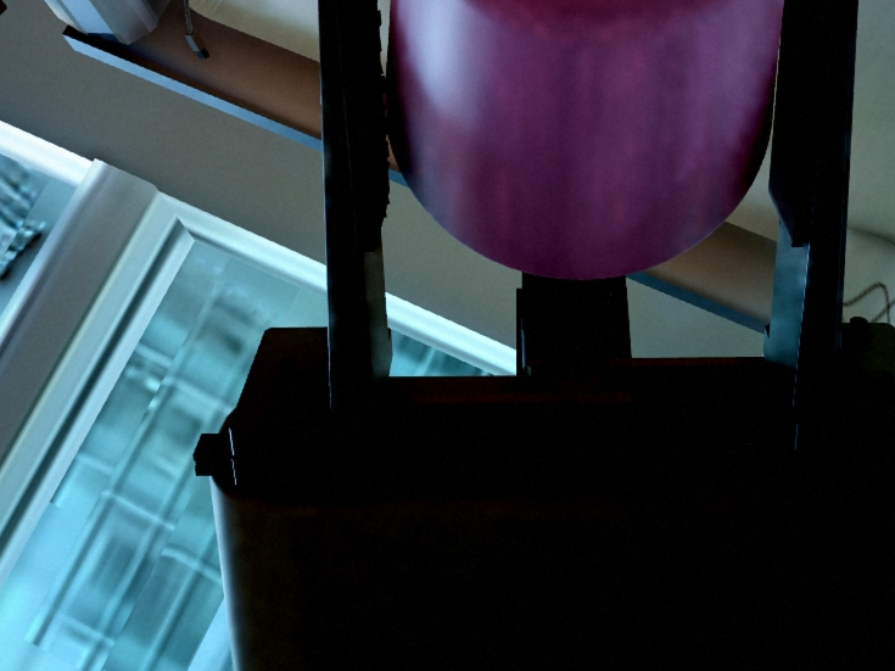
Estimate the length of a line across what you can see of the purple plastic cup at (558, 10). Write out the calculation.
Physical span ≈ 5.8 cm
Edge pixels: (389, 3), (781, 20)
Span in pixels = sqrt((781 - 389)^2 + (20 - 3)^2) = 392 px
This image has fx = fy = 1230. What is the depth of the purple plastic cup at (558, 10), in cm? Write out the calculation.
Distance = focal length * physical span / span in pixels = 1230 * 5.8 / 392 = 18.2 cm
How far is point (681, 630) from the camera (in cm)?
24.3
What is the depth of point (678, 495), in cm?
23.2
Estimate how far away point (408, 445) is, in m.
0.241
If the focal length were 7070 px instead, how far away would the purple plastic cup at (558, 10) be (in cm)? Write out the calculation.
Distance = focal length * physical span / span in pixels = 7070 * 5.8 / 392 = 104.6 cm
